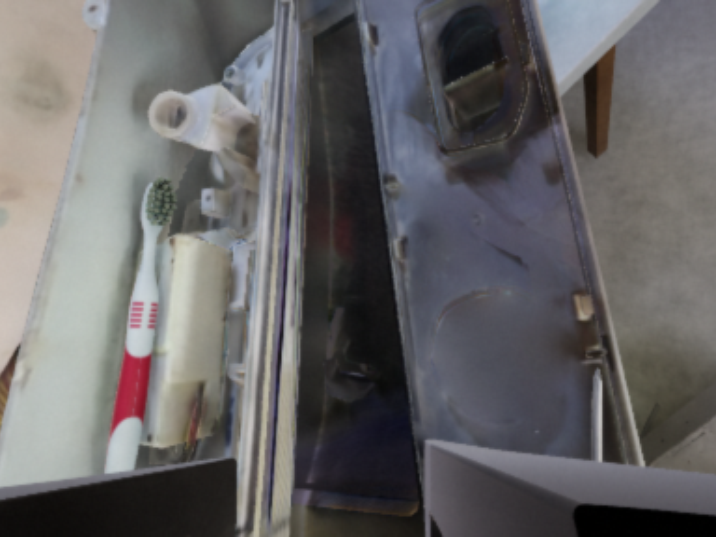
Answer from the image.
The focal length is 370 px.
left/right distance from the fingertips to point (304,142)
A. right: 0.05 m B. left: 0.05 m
B
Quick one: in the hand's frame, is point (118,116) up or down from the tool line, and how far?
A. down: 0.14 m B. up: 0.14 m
B
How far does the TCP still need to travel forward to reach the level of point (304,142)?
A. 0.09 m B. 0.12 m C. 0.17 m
C
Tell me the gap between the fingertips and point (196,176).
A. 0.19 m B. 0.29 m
B
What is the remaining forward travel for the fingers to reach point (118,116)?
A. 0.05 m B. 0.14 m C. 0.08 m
B
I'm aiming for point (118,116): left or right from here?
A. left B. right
A
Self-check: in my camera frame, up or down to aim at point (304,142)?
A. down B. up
B
